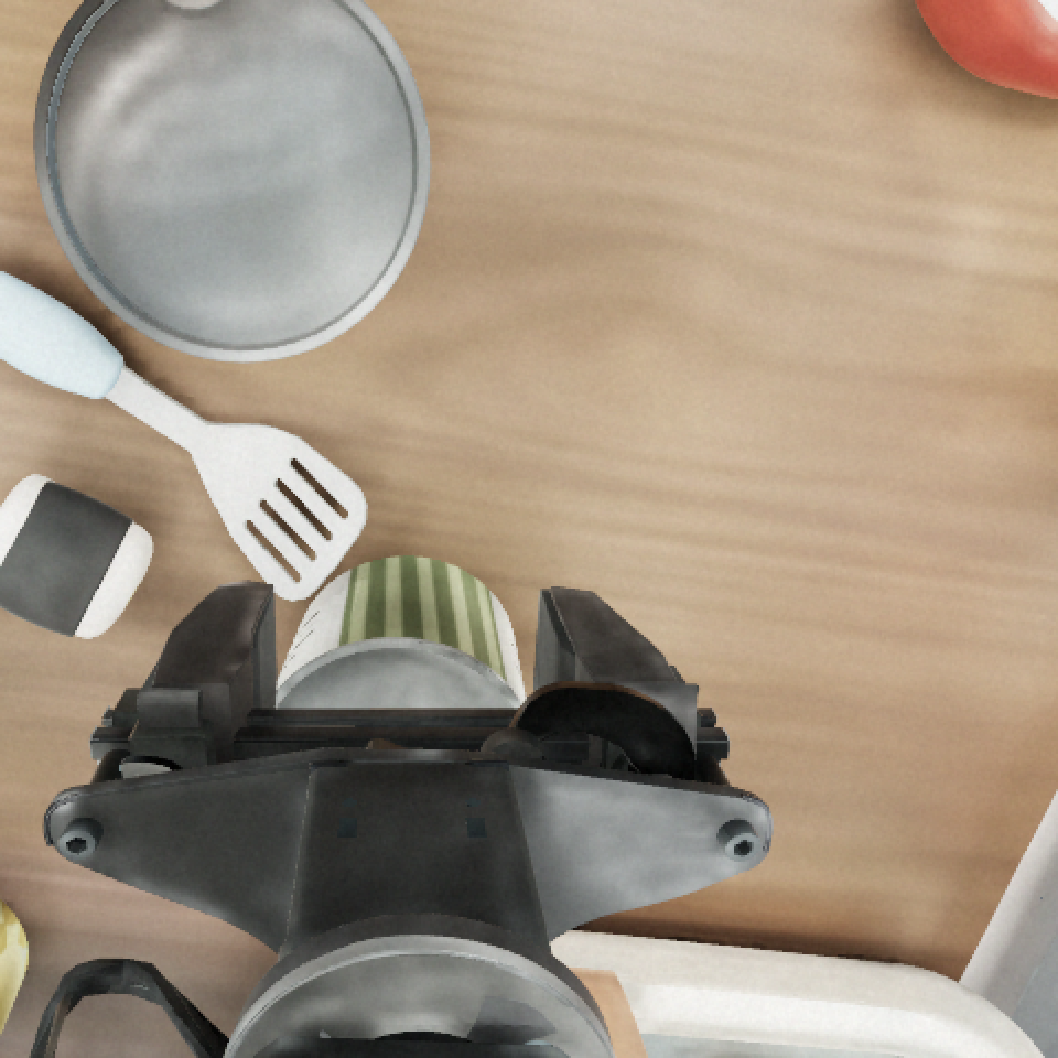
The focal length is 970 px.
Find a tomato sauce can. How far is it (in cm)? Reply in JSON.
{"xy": [263, 197], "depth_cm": 16.0}
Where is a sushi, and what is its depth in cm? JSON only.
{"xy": [67, 556], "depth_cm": 22.7}
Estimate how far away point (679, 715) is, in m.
0.148
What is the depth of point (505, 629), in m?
0.252
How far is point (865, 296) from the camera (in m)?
0.236
